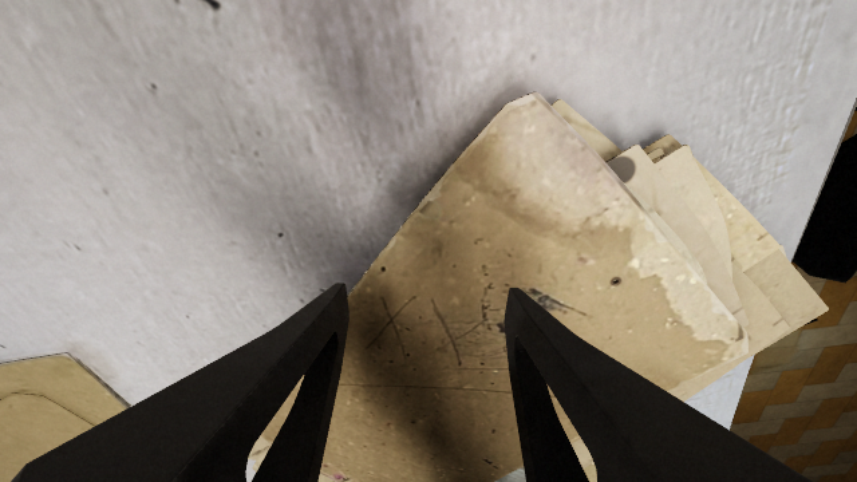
Question: For alignment with the spot at pixel (233, 63), would you move the gripper left or right?
Answer: left

Question: Distance the end effector must still advance to draw level with the spot at pixel (738, 145)?
Answer: approx. 78 millimeters

Question: Would you say the spot at pixel (81, 327) is left or right of the gripper?
Answer: left

Question: Looking at this frame, should the TCP go left to align with the spot at pixel (738, 145)? Write 1 for yes and 0 for no.
Answer: 0

Question: What is the projected distance from the fingertips to the spot at pixel (233, 63) along the approach direction?
Answer: approx. 73 millimeters

Question: Determine the axial distance between the fingertips and the spot at pixel (81, 327).
Answer: approx. 69 millimeters

